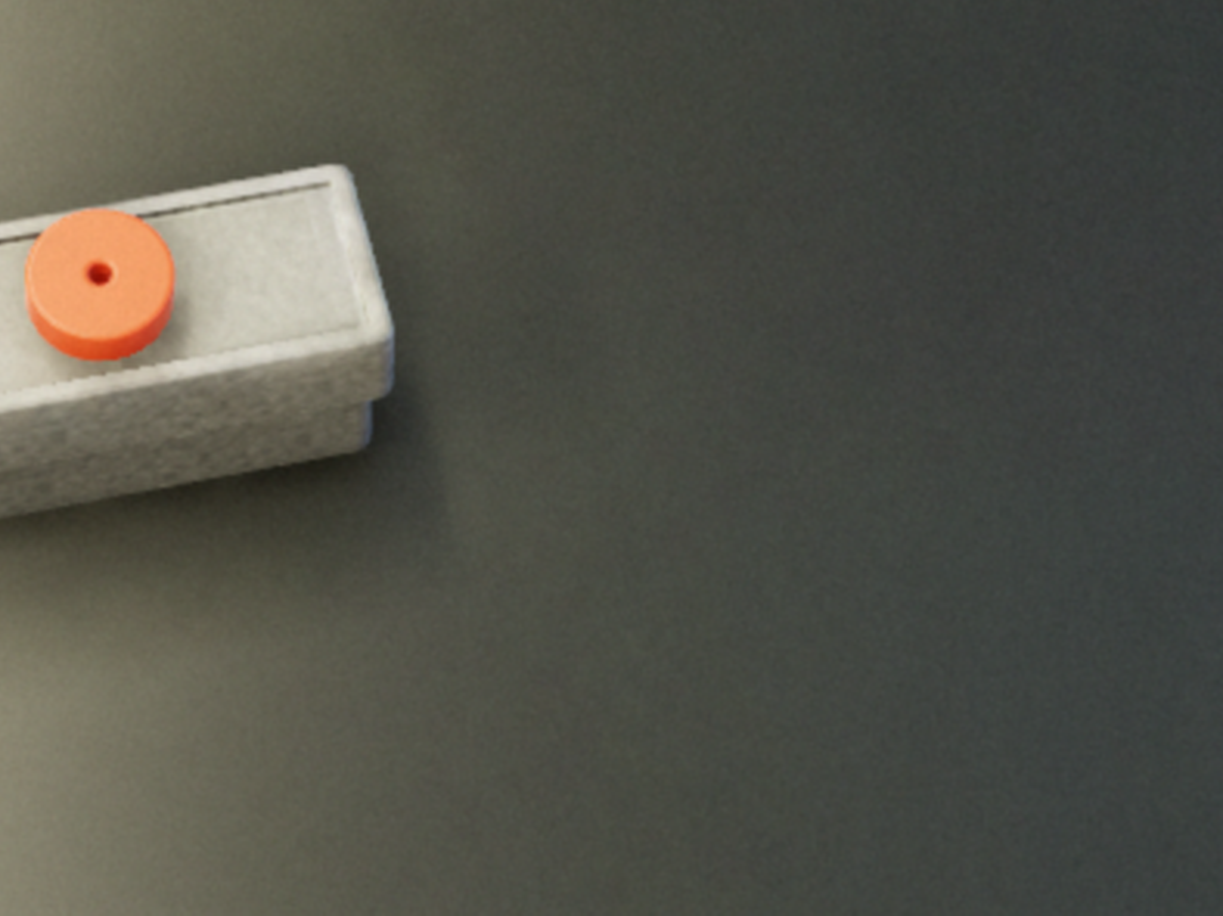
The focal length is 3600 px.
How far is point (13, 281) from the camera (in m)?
0.826
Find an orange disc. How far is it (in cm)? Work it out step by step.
Location: (79, 296)
Opposite edges: (99, 208), (99, 360)
Apparent size = 360 - 208 = 152 px
True size ~ 3.6 cm
Distance = focal length * true size / apparent size = 3600 * 3.6 / 152 = 85.3 cm
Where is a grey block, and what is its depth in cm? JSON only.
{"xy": [299, 302], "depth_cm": 83.0}
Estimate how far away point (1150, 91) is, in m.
0.947
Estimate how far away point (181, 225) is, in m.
0.837
